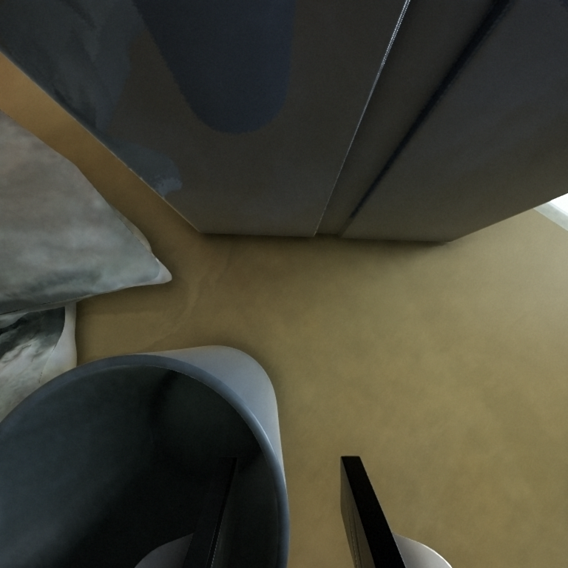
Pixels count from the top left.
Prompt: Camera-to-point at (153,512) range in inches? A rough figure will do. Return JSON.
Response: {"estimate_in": 4}

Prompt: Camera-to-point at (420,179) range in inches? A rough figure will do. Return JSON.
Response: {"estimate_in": 4}

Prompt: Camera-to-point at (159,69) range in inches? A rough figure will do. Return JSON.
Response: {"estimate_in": 2}

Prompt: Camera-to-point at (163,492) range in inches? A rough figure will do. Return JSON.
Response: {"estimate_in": 5}

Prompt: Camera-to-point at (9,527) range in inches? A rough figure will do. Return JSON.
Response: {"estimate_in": 3}

